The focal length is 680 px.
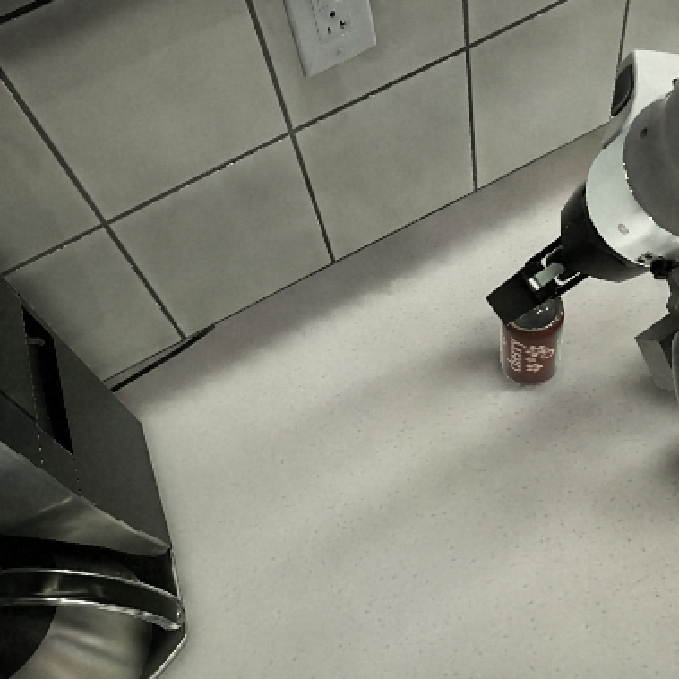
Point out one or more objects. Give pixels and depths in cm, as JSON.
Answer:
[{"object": "coffee carafe", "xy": [86, 651], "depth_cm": 52.9}]

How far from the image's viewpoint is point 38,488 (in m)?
0.465

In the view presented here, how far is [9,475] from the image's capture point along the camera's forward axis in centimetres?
44.3

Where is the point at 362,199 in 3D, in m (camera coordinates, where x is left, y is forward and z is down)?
(-0.027, 0.779, -0.160)

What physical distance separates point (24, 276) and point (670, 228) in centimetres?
56.3

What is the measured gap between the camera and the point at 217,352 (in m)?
0.797

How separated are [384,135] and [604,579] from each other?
18.84 inches

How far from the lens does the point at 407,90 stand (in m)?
0.697

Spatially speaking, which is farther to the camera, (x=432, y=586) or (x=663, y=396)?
(x=663, y=396)

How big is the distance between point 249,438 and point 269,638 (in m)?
0.201

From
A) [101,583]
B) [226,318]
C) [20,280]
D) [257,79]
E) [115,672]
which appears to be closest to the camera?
[101,583]

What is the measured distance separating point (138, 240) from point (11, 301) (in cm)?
17.1

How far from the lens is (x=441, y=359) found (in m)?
0.730

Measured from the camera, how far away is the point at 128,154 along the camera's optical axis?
2.006 ft

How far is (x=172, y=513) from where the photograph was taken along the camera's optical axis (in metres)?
0.693

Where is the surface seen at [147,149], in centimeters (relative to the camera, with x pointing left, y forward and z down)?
(17.4, 61.6, -17.3)

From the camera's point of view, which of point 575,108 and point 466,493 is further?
point 575,108

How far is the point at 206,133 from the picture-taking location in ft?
2.070
